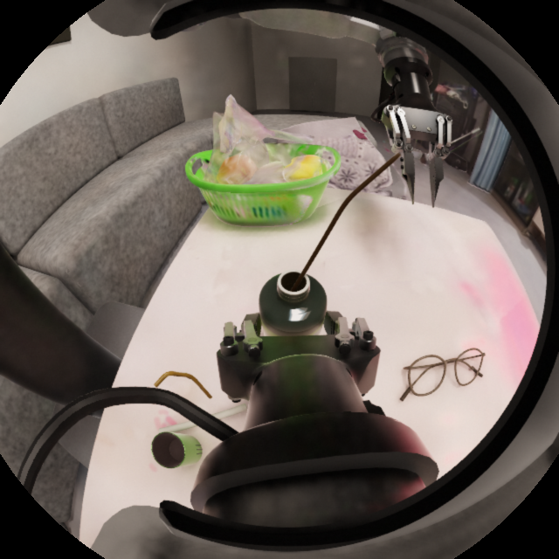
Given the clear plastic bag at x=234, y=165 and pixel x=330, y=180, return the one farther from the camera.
pixel x=330, y=180
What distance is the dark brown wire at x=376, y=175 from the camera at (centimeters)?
13 cm
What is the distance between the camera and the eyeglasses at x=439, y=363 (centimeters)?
22 cm
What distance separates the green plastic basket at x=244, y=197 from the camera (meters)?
0.33 m
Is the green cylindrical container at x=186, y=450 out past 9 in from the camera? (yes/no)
no
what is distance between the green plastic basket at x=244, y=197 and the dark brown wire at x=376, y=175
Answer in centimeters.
24 cm
